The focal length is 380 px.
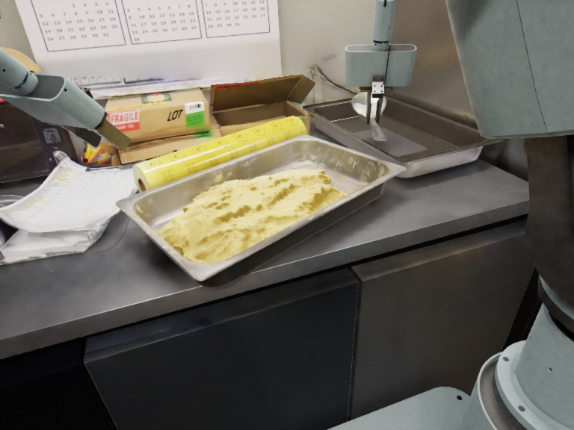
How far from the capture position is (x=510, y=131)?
0.896 feet

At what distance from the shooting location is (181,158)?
85.7cm

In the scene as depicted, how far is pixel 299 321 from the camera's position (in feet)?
2.369

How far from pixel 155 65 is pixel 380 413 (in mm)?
1112

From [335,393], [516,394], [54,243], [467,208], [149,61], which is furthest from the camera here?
[149,61]

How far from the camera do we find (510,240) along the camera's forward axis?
32.71 inches

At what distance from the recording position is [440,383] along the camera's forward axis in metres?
1.055

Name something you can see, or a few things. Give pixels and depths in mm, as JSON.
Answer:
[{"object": "yellow cling film roll", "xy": [247, 145], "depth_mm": 946}, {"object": "metal tray", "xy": [346, 163], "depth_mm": 943}]

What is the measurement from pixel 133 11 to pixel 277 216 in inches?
28.46

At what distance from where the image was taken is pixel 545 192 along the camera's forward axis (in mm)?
298

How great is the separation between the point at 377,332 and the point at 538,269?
0.553 meters

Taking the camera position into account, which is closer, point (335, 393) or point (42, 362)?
point (42, 362)

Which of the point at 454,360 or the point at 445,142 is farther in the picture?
the point at 445,142

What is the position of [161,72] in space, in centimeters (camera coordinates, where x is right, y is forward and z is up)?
(-36.1, 108.9, 41.1)

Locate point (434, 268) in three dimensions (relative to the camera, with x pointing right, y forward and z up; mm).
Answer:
(308, 787, -112)

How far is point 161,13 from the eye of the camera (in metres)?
1.027

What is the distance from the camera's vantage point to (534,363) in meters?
0.379

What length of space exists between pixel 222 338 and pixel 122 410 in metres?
0.220
